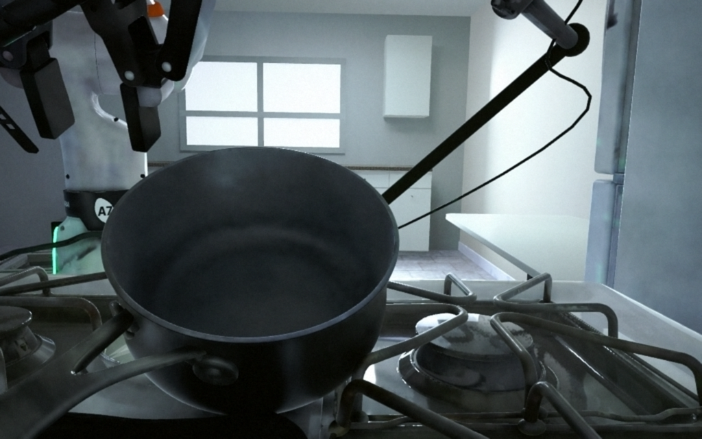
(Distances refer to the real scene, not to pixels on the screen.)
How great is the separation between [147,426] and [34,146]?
144 mm

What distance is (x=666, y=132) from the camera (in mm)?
470

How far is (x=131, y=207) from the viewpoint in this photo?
291 mm

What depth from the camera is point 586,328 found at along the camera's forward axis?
410mm

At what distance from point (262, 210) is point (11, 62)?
190mm

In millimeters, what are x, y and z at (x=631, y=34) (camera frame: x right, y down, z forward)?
(315, -207, 538)

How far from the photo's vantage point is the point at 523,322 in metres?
0.34

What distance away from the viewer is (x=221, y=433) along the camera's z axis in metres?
0.23

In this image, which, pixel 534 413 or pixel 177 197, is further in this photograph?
pixel 177 197

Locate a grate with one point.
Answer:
[16, 292]

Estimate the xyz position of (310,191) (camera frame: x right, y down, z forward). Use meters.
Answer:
(-0.030, -0.021, 0.356)

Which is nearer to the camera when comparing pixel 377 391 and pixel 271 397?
pixel 377 391

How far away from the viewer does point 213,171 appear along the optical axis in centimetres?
33.8

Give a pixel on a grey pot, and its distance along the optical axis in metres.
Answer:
(295,307), 0.338 metres

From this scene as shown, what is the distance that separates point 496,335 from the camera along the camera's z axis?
360 mm

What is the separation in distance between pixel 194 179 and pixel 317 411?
0.569ft

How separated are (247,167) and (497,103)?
1.981 ft

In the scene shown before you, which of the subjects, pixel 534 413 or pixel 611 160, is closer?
pixel 534 413

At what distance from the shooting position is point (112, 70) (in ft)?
2.17
